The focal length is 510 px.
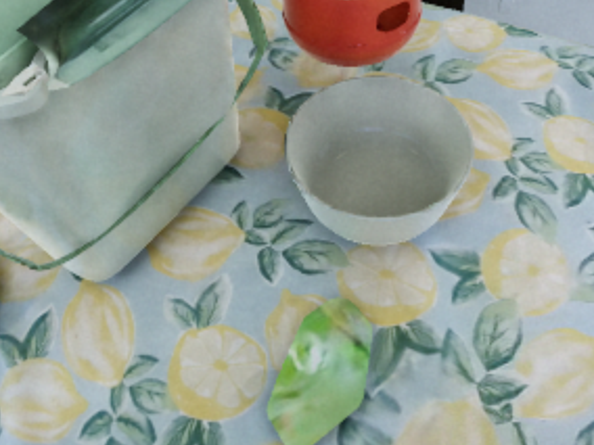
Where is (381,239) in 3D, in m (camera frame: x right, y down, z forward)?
(0.063, 0.013, 0.378)

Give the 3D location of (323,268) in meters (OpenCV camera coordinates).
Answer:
(0.020, 0.036, 0.401)

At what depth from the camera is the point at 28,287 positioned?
41.3 cm

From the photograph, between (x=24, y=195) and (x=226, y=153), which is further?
(x=226, y=153)

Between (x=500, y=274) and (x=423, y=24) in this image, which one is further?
(x=423, y=24)

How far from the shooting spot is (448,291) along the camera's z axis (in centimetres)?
37.8

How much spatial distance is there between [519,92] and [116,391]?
0.463m

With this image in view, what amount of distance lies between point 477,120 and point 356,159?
0.131 metres

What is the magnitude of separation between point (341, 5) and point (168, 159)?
176 millimetres

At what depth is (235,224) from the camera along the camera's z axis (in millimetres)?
431

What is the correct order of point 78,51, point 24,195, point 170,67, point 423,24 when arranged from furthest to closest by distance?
1. point 423,24
2. point 170,67
3. point 24,195
4. point 78,51

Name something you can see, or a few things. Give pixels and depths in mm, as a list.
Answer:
- gray bowl (337, 149): 450 mm
- red container (350, 21): 357 mm

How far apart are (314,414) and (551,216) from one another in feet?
0.826

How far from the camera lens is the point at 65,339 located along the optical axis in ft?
1.262

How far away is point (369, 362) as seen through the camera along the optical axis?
0.356 metres

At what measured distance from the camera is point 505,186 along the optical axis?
42.2 cm

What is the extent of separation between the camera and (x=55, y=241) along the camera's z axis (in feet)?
1.121

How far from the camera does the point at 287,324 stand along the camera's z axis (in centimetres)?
37.9
